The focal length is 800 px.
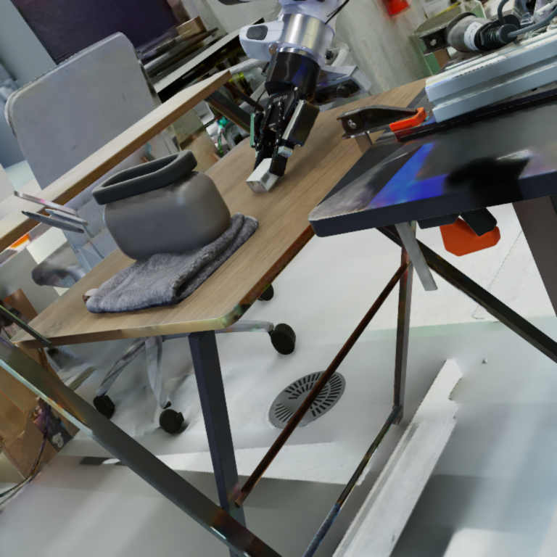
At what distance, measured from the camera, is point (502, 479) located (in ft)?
4.755

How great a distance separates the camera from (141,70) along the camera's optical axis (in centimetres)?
211.2

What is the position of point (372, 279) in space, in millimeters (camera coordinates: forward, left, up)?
(2413, -285, -3)

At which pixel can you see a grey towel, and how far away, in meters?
[153, 280], 0.969 meters

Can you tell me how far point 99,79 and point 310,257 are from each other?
3.570 ft

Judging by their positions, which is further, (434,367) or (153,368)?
(153,368)

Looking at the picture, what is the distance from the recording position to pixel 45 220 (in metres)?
0.992

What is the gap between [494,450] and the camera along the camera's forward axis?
5.009ft

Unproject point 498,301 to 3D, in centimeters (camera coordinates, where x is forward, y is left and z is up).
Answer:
(146.1, -40.5, -4.2)

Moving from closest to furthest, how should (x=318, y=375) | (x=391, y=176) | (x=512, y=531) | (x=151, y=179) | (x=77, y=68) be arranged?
(x=391, y=176), (x=151, y=179), (x=512, y=531), (x=77, y=68), (x=318, y=375)

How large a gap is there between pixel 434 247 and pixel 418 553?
1177mm

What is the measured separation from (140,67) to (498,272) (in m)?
1.092

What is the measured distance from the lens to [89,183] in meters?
1.183

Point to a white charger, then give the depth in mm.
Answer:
[258,178], 1113 mm

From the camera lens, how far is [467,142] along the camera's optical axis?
0.792 meters

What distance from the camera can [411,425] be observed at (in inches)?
67.49

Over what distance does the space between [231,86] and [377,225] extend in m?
0.782

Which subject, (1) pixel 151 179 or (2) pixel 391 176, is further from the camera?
(1) pixel 151 179

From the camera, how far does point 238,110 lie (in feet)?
4.973
